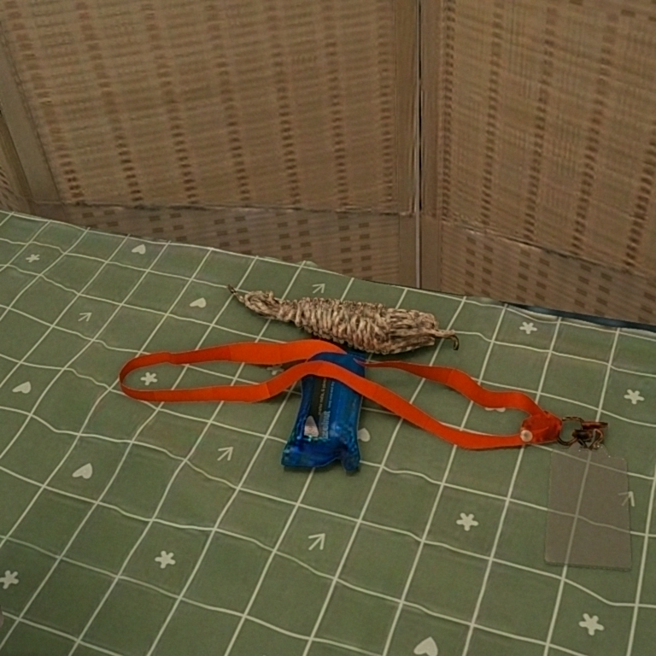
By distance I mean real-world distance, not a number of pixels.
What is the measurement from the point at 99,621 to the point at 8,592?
73mm

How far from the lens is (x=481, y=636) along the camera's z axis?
0.543 meters

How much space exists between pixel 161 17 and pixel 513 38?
33.4cm

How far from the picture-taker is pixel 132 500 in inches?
25.18

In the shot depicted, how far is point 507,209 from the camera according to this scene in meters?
0.926

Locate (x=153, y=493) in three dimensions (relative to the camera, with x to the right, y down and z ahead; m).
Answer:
(-0.130, 0.123, 0.643)

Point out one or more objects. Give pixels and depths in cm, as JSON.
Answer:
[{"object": "orange lanyard", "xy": [248, 354], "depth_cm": 72.6}, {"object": "blue packet", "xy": [325, 405], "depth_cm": 65.8}, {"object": "translucent card holder", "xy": [587, 518], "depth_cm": 59.3}]

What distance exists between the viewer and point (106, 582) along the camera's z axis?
59.3 cm

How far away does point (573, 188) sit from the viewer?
847 mm

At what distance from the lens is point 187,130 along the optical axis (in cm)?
91.6

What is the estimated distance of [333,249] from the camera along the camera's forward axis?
1.052 metres

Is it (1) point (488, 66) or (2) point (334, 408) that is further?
(1) point (488, 66)

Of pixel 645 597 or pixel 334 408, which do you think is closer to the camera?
pixel 645 597

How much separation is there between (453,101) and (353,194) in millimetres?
166

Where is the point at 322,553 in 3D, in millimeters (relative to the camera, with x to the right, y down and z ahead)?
(-4, 155, 595)

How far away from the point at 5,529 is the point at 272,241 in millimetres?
502

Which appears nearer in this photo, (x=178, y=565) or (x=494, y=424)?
(x=178, y=565)

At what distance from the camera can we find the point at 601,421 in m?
0.656
